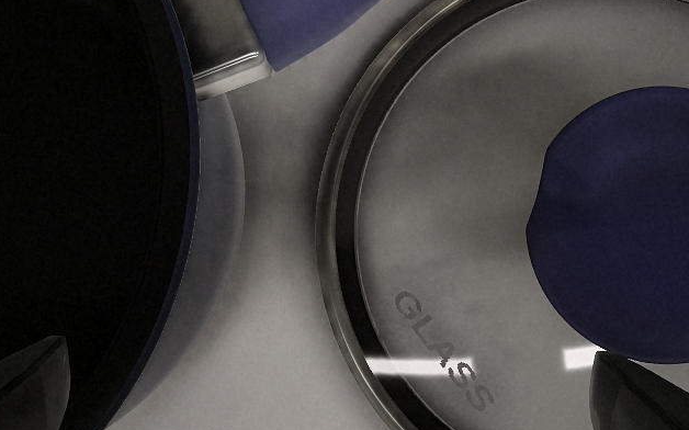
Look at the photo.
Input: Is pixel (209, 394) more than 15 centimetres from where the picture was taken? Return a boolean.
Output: True
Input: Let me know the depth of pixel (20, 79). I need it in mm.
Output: 237 millimetres.
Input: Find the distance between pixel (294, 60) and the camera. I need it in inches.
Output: 6.8 inches.
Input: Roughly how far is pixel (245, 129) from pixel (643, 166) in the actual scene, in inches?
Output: 4.7 inches.
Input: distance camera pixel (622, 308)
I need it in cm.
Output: 17.3 centimetres.
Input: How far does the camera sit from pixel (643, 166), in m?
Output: 0.176 metres.
